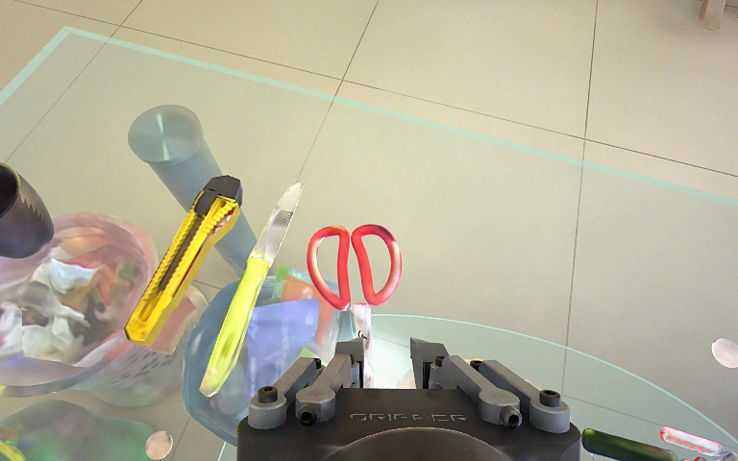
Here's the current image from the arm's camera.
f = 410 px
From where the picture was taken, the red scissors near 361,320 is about 31.8 cm away.
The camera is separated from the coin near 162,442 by 28.1 cm.
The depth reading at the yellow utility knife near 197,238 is 33.4 cm.
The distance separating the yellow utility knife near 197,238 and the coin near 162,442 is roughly 14.7 cm.
